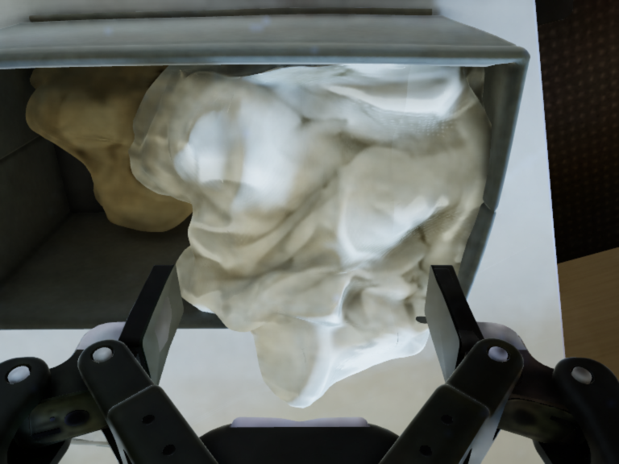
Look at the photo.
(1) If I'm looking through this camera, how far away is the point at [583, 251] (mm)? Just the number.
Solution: 1353
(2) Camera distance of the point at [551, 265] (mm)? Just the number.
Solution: 402
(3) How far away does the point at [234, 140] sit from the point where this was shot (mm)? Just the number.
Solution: 197
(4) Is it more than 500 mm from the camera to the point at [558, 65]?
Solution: Yep
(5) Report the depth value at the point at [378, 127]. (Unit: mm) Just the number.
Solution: 220
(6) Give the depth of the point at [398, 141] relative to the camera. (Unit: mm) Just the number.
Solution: 226
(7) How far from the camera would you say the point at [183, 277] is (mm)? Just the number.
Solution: 258
